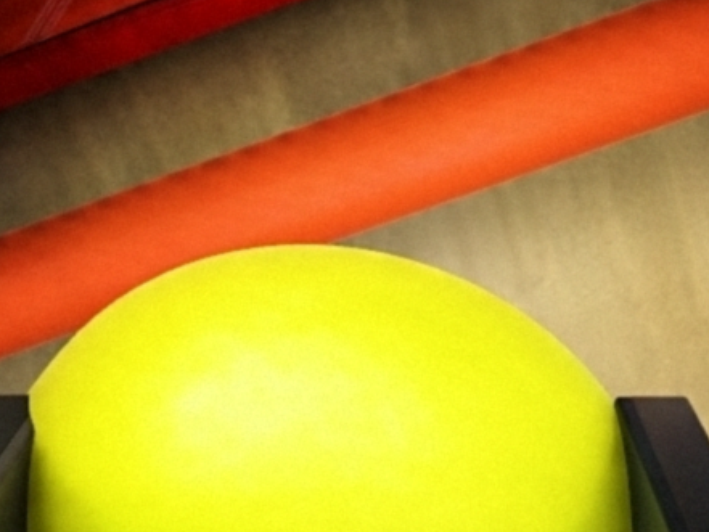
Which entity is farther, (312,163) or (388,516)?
(312,163)

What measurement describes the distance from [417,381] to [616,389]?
0.186 meters

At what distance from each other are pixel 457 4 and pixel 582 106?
0.243ft

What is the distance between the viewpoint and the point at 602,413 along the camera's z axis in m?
0.105

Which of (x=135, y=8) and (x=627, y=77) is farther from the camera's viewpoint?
(x=135, y=8)

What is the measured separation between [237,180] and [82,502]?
10.4 cm

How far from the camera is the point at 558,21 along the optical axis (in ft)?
0.830

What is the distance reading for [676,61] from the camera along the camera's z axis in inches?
7.29

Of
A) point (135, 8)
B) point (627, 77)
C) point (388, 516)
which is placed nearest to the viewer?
point (388, 516)

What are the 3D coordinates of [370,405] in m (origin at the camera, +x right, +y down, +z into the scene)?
(0.001, 0.011, 0.094)

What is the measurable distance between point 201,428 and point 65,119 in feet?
0.601

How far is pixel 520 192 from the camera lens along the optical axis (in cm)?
26.2

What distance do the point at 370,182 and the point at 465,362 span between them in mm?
96

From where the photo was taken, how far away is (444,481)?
0.093 meters

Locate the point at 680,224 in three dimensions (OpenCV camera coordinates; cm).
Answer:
(7.3, -0.9, 26.2)

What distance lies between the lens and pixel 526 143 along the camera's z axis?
19.0 cm

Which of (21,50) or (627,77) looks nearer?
(627,77)

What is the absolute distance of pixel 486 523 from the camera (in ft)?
0.304

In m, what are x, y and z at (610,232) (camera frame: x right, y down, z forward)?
(0.057, -0.008, 0.263)

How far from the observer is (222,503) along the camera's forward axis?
0.092 metres

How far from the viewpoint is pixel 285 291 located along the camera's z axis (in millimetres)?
102

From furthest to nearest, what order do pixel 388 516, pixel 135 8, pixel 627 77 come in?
pixel 135 8, pixel 627 77, pixel 388 516
